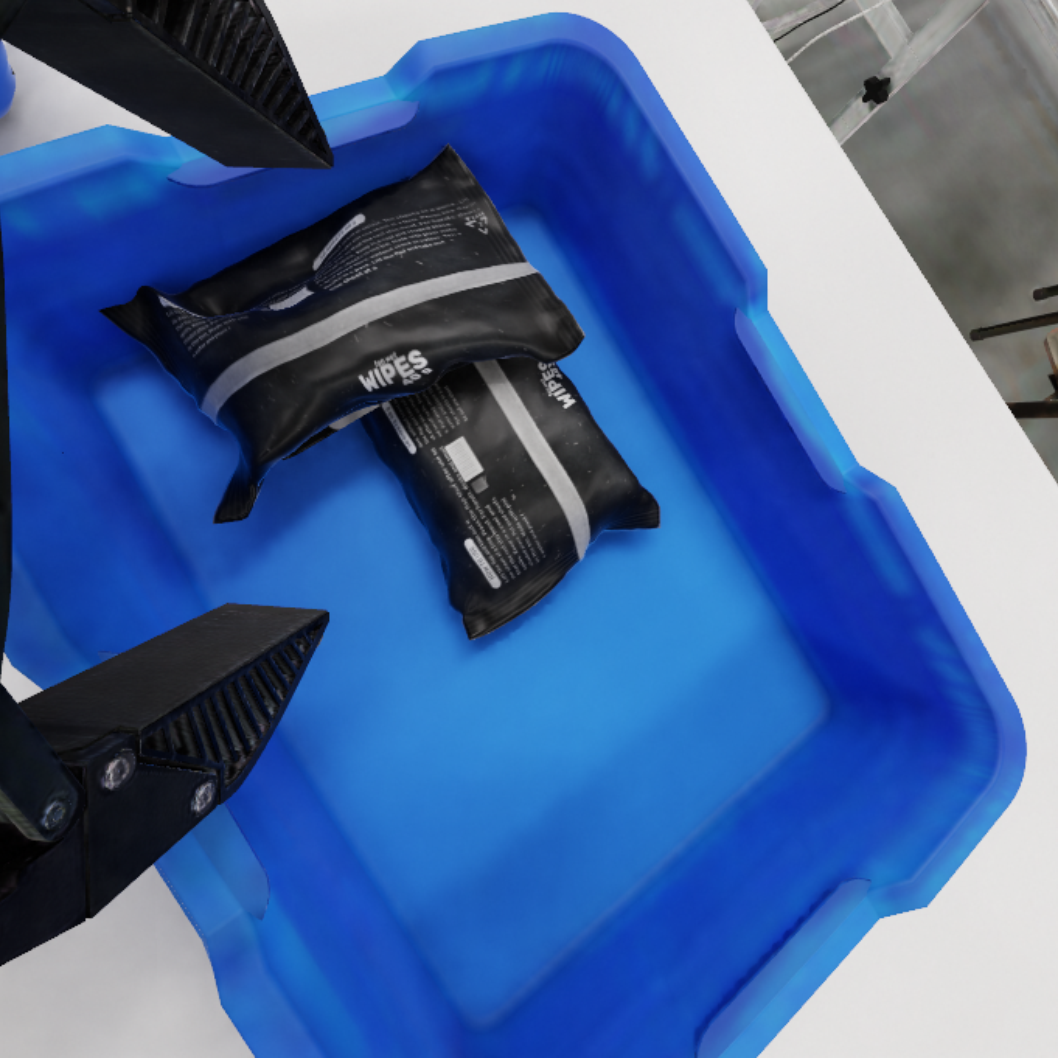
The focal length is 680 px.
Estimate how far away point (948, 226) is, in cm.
149.0
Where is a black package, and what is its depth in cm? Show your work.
Location: (519, 511)
Edges: (422, 526), (599, 425)
Size in the image = √((599 - 422)² + (526 - 425)²) = 204 px
Physical size ≈ 7.4 cm
Distance = focal length × physical size / size in the image = 680 × 7.4 / 204 = 24.7 cm
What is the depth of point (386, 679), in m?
0.25
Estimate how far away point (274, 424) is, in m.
0.20
